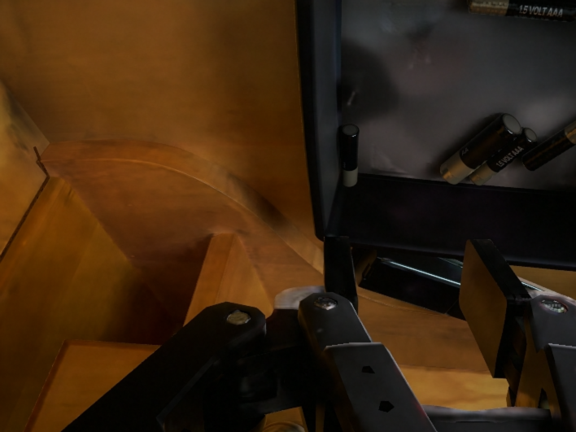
How big is the gap between the gripper tips and the thick battery seen at (471, 156)? Roughly 15.8 cm
How big is the gap between the gripper tips and the thin battery seen at (346, 151)? Roughly 16.4 cm
How big is the gap between the gripper tips and the spot at (378, 224)? Roughly 16.8 cm
How big is the gap between the gripper tips and the spot at (516, 79)? Roughly 15.5 cm
